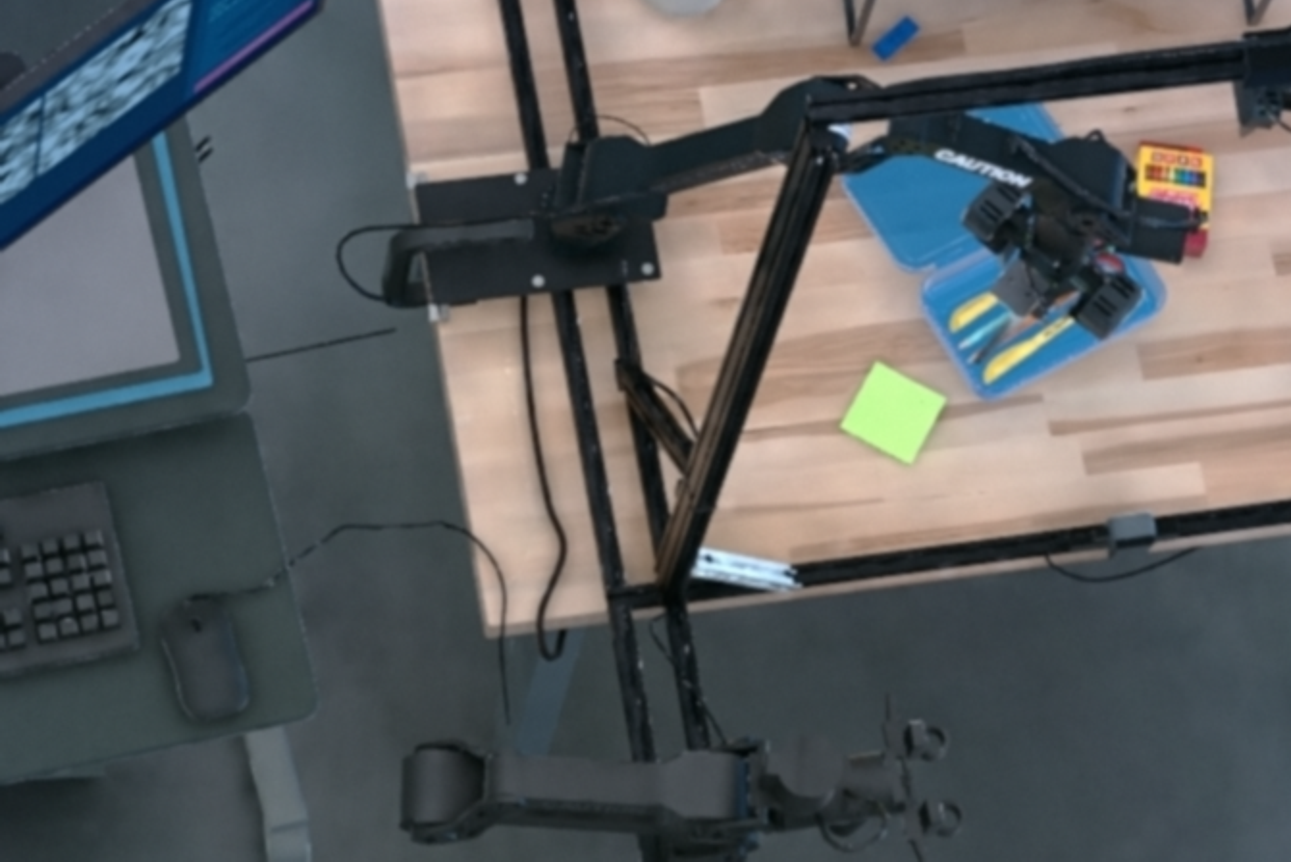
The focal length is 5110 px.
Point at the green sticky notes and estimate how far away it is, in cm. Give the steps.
Pixel: (893, 419)
Edge pixels: (857, 394), (927, 431)
Size in the image = √((927 − 857)² + (431 − 394)²) = 79 px
Actual size ≈ 7.4 cm
Distance = focal length × actual size ÷ size in the image = 5110 × 7.4 ÷ 79 = 478.7 cm
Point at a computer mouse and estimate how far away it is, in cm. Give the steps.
Pixel: (212, 664)
Edge pixels: (187, 603), (220, 715)
Size in the image = √((220 − 187)² + (715 − 603)²) = 117 px
Actual size ≈ 11.0 cm
Distance = focal length × actual size ÷ size in the image = 5110 × 11.0 ÷ 117 = 480.4 cm
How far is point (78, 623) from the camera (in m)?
4.57
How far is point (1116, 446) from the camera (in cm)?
484.9
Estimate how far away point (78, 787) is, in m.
5.46
